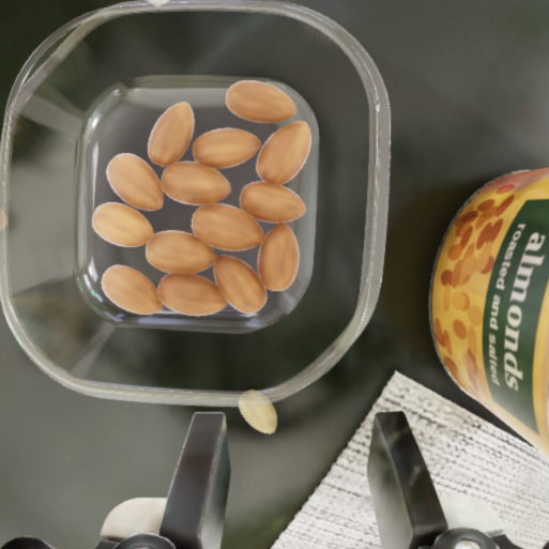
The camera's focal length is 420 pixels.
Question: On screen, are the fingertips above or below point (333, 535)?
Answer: In the image, the fingertips are above point (333, 535).

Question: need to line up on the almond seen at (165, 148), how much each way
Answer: Depth aside, aligning with the almond seen at (165, 148) needs a move of 3.5 cm to the left and 6.9 cm up.

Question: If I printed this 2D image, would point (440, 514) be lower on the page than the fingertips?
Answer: Yes.

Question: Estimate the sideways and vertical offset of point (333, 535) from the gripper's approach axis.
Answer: To center point (333, 535) on the tool axis, the gripper moves 1.5 cm to the right and 6.2 cm down.

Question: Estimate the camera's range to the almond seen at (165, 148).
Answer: The camera sees the almond seen at (165, 148) at a depth of 10.2 cm.

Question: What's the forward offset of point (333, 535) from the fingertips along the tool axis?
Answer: Along where the gripper points, the separation between its tips and point (333, 535) is 1.5 cm.

